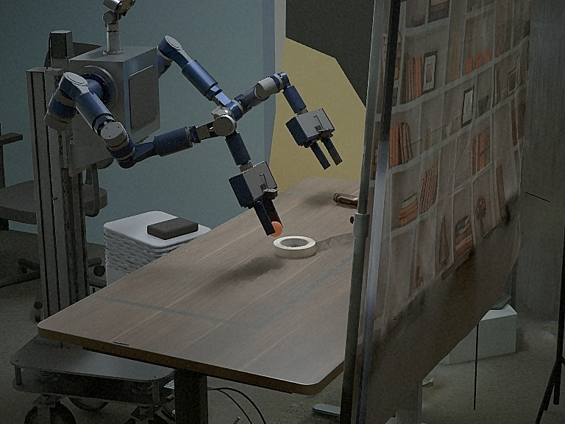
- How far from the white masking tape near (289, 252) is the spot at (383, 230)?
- It's about 0.67 metres.
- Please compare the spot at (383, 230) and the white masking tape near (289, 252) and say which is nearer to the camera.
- I'd say the spot at (383, 230).
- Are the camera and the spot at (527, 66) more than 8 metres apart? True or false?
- false
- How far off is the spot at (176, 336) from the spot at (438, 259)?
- Looks like 0.76 metres.
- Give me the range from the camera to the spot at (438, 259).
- Close to 3.08 metres.
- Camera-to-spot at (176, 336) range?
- The spot at (176, 336) sits about 2.72 metres away.
